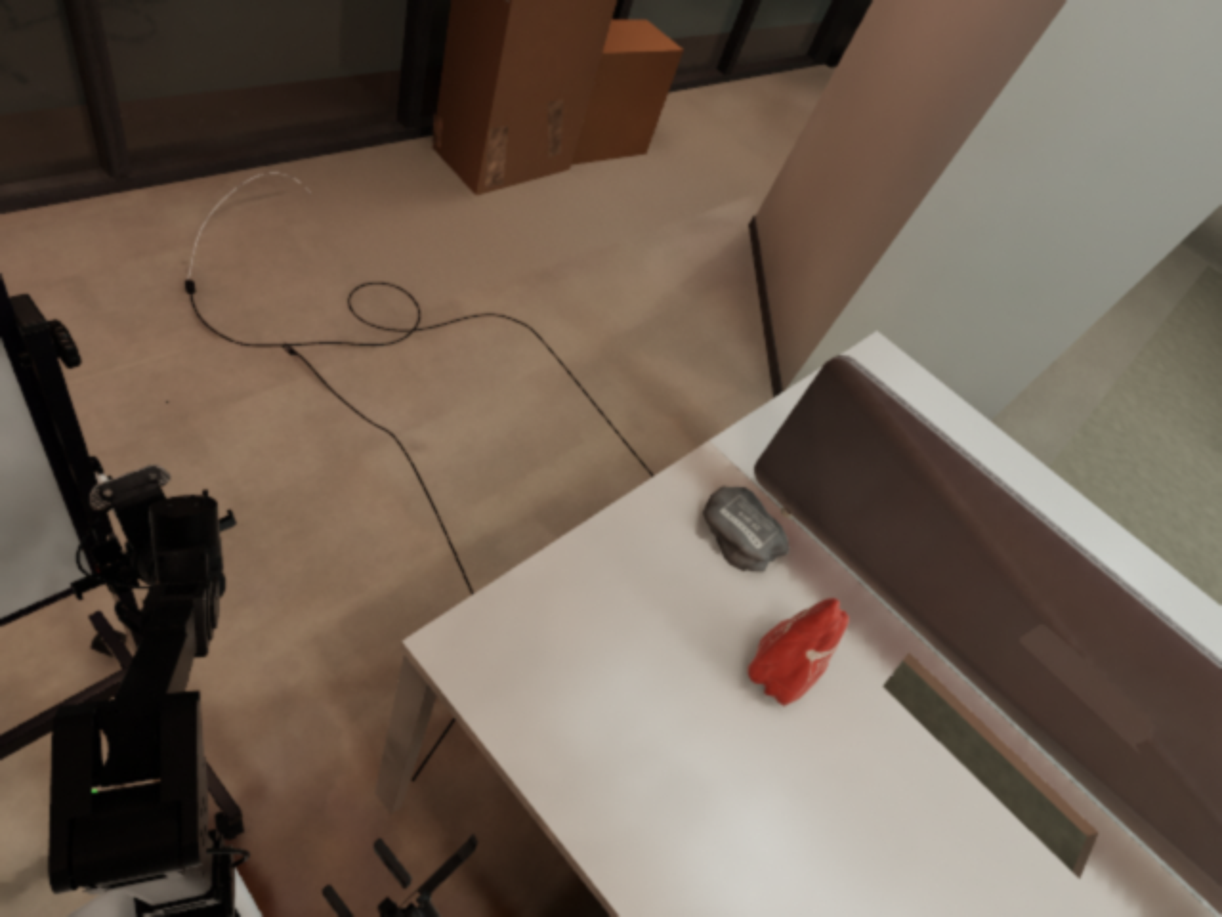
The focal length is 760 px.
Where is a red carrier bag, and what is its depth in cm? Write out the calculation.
Pixel: (785, 673)
Edge pixels: (779, 624), (824, 670)
Apparent span = √((824 - 779)² + (670 - 624)²) = 64 px
Real span ≈ 9.4 cm
Distance = focal length · real span / apparent span = 760 · 9.4 / 64 = 111.6 cm
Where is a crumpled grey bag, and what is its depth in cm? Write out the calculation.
Pixel: (764, 541)
Edge pixels: (714, 491), (768, 563)
Apparent span = √((768 - 714)² + (563 - 491)²) = 90 px
Real span ≈ 15.6 cm
Distance = focal length · real span / apparent span = 760 · 15.6 / 90 = 131.7 cm
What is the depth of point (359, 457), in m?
2.094
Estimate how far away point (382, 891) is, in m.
1.480
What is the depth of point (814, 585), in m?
1.312
